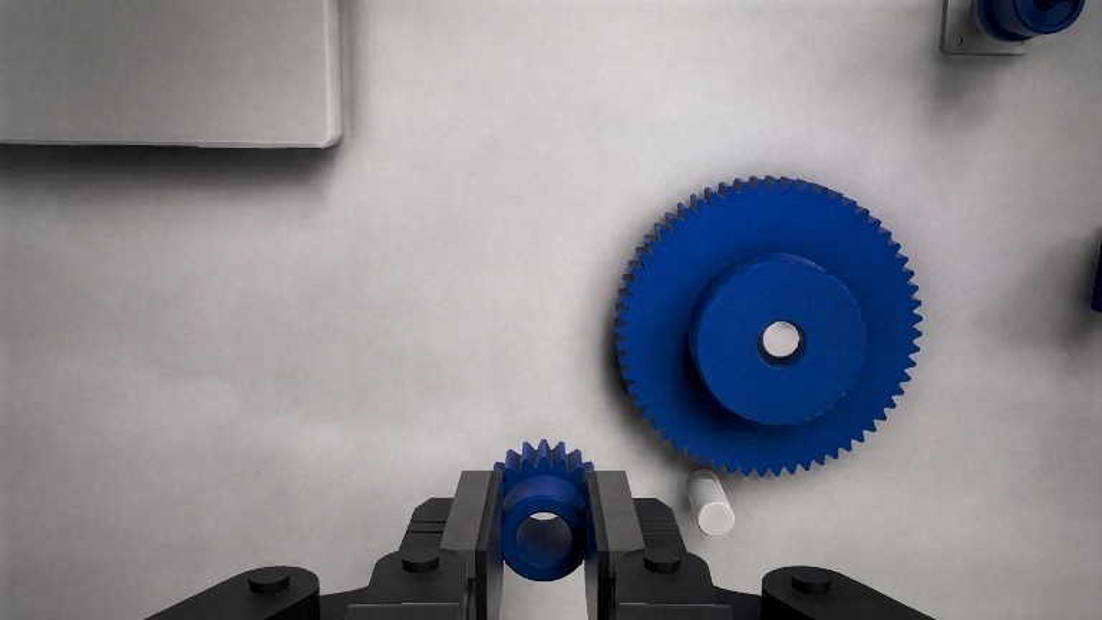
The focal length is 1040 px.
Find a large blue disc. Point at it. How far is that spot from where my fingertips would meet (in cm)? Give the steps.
Where the fingertips would meet: at (543, 540), depth ≈ 17.4 cm
Large blue disc: at (860, 359), depth ≈ 20.4 cm
Forward = object depth - fingertip depth = 20.4 - 17.4 = 3.0 cm
Right of the fingertips ≈ 6.2 cm
Down from the fingertips ≈ -2.9 cm
Total distance = √(forward² + right² + down²) = √(3.0² + 6.2² + (-2.9)²) = 7.5 cm
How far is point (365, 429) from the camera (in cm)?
22.8
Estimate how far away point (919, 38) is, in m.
0.21
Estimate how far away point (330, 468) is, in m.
0.23
